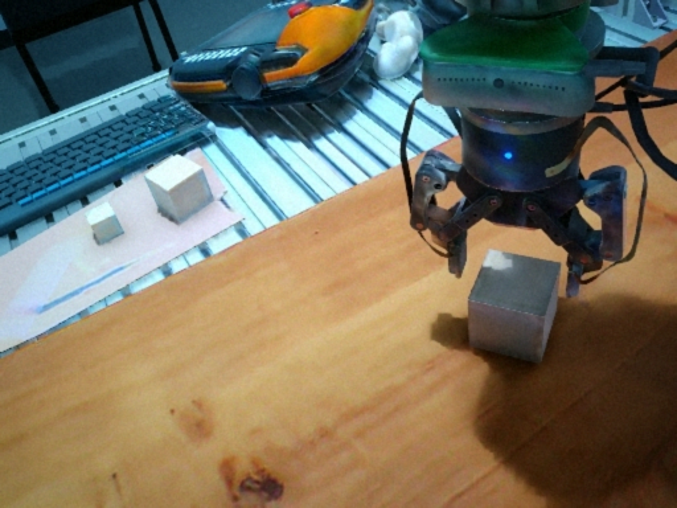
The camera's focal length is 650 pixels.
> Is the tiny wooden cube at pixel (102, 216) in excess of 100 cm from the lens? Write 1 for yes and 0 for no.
0
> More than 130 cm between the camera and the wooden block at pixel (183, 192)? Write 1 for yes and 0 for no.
0
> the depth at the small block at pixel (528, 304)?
49.0 cm
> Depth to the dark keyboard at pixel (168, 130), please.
84.9 cm
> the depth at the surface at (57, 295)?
67.5 cm
